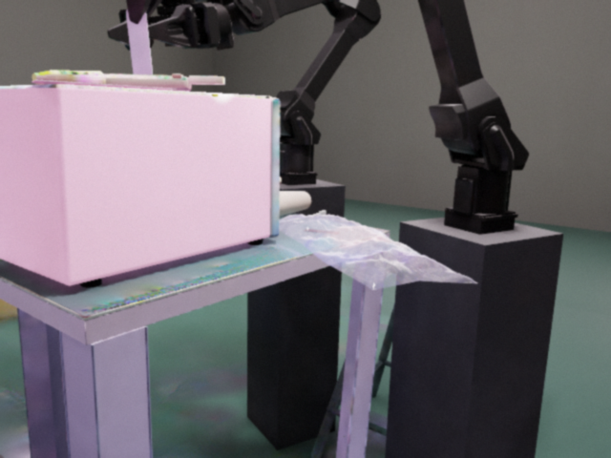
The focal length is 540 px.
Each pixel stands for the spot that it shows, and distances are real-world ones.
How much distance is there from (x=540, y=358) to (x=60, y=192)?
595 mm

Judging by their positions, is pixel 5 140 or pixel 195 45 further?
pixel 195 45

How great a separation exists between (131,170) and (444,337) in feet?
1.390

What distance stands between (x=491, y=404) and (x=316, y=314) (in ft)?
1.525

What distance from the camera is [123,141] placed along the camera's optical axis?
41.3cm

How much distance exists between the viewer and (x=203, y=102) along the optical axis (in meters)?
0.470

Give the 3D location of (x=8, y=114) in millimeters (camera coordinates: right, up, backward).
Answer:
(-226, 87, -413)

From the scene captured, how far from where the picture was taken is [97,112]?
1.290 ft

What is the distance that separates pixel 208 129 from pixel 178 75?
56 mm

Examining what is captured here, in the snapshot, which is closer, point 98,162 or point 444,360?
point 98,162

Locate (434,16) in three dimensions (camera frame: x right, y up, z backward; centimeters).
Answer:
(14.3, 23.5, -60.2)

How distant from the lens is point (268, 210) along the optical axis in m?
0.558

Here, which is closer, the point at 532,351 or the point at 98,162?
the point at 98,162

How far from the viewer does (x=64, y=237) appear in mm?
388

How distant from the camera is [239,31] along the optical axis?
955mm

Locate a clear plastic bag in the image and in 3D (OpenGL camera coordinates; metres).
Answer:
(368, 262), at (0.054, -0.029, -0.463)

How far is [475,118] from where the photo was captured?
2.018 ft

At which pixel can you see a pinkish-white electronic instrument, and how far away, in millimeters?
(211, 153), 485 millimeters

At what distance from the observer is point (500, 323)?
24.99 inches
